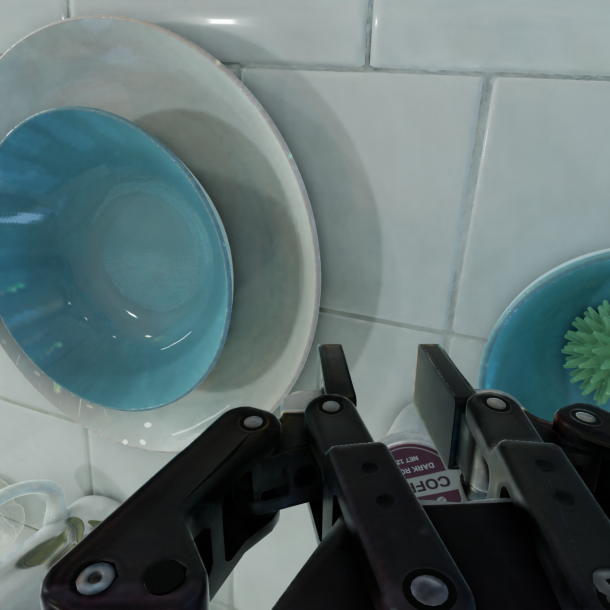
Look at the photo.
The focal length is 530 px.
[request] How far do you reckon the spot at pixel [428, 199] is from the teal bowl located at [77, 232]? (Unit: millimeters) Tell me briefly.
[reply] It's about 190 mm.
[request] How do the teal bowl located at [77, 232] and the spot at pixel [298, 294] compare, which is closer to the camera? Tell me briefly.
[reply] Should be the spot at pixel [298, 294].
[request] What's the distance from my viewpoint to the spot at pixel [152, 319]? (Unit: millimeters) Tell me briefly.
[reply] Its depth is about 297 mm.
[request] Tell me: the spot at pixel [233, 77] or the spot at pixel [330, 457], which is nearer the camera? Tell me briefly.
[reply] The spot at pixel [330, 457] is closer to the camera.
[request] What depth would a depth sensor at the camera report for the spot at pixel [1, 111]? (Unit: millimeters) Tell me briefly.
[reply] Its depth is about 278 mm.
